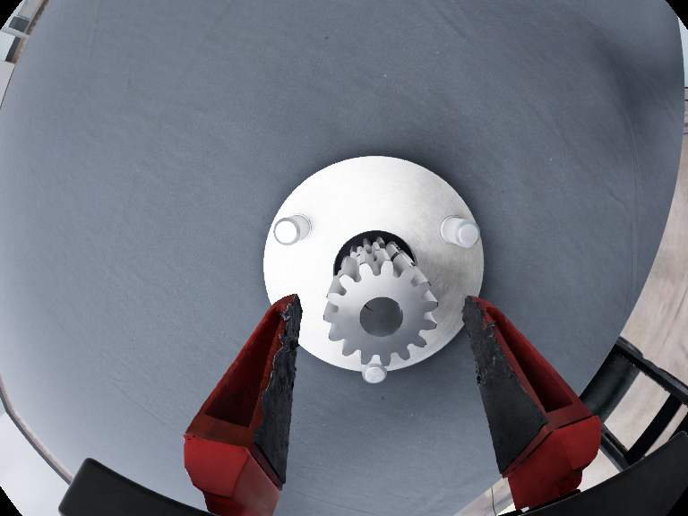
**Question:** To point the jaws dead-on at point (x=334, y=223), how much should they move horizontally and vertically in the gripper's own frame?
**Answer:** You'd go 2.5 centimeters to the left and 0.7 centimeters up.

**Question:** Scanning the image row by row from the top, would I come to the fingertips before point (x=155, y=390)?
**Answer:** Yes.

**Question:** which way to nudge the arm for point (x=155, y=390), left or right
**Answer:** That's left.

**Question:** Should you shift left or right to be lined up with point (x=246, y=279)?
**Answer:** Left for point (x=246, y=279).

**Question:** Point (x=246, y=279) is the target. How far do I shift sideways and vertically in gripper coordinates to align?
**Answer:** Aligning the claw with point (x=246, y=279) in the end effector's frame takes 8.4 centimeters to the left and 3.1 centimeters down.

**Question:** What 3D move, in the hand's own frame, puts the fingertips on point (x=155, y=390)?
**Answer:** The TCP reaches point (x=155, y=390) after a tool-frame translation of 19.8 centimeters to the left, 14.3 centimeters down and 3.5 centimeters forward.

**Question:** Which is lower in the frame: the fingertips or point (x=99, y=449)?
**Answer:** In the frame, point (x=99, y=449) appears lower than the fingertips.

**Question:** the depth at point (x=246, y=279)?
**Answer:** Point (x=246, y=279) sits about 18.1 centimeters away.

